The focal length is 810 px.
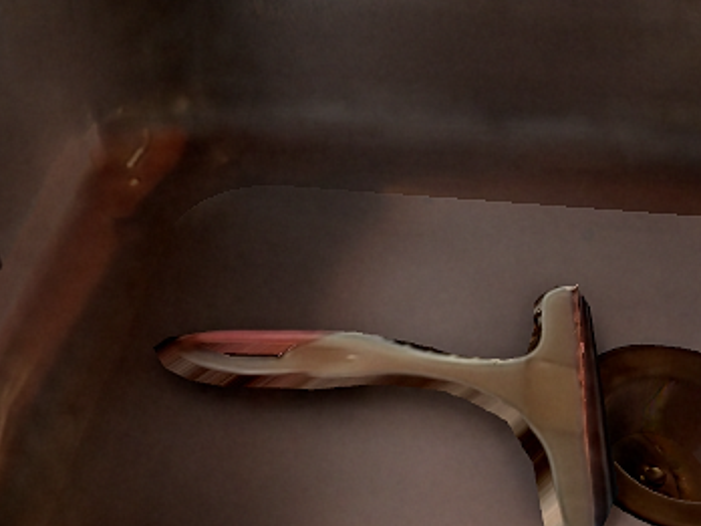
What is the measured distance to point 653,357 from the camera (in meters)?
0.326

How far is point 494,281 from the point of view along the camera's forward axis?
13.62 inches

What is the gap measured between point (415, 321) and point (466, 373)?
0.145 ft

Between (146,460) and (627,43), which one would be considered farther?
(627,43)

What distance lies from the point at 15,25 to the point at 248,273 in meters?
0.126

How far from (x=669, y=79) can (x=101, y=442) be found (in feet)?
0.928

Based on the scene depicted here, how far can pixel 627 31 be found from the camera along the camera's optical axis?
1.146 feet

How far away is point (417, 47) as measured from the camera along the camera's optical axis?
36.6 centimetres

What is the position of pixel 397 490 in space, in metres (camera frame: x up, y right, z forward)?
(-0.078, 0.016, 0.271)

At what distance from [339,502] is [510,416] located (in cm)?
6.8

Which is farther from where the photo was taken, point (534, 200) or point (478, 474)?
point (534, 200)

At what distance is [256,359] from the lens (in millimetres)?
292

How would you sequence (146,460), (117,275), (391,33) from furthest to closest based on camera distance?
(391,33), (117,275), (146,460)

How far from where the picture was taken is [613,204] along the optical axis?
0.372 metres

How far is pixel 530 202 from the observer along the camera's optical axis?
1.225 feet

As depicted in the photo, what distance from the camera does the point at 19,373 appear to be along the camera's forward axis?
0.286m

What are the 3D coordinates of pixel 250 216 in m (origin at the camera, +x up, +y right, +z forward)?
(0.021, -0.045, 0.369)
